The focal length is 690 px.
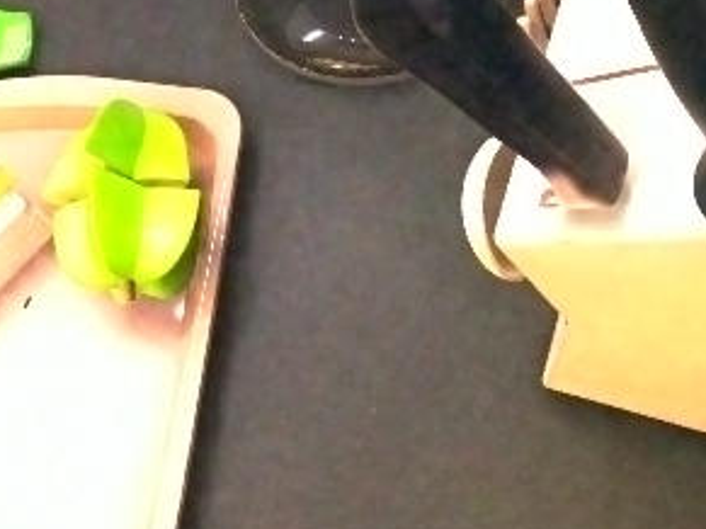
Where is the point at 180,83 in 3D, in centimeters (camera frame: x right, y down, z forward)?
(-6.8, -7.1, 28.6)

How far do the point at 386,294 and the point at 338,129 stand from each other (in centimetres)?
6.9

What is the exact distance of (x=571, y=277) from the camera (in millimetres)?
133

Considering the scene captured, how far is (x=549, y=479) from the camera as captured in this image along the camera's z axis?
0.207m

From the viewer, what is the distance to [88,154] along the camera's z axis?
220mm

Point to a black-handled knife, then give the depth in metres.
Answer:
(459,47), 0.087 metres

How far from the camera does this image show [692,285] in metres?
0.119

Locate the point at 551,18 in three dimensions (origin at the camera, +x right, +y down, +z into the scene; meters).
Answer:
(0.047, -0.056, 0.164)

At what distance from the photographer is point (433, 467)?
21.4 cm

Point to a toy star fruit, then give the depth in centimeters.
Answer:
(146, 256), 21.9 centimeters

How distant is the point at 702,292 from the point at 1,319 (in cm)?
23.4

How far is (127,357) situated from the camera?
0.242 metres

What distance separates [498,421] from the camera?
0.216m

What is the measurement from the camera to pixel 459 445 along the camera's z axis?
0.215 metres

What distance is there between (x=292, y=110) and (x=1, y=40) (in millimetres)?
132
